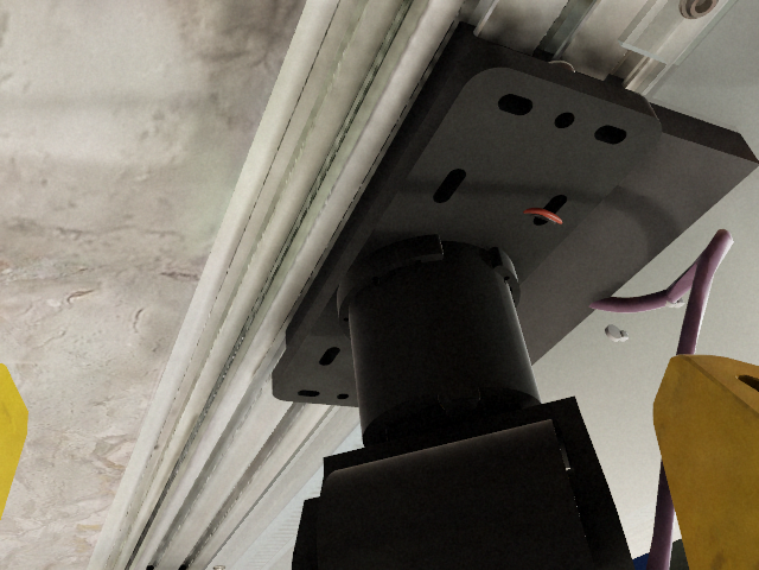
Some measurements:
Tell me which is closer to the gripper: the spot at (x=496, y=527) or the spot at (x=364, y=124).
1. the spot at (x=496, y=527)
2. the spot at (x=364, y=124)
1.
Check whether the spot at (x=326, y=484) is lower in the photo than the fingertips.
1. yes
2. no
1.
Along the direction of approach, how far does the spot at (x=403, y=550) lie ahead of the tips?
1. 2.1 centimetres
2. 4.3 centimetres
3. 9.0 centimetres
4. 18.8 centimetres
1.
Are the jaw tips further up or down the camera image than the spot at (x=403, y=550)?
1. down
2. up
2.
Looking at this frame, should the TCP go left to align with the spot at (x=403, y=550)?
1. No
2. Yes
1.
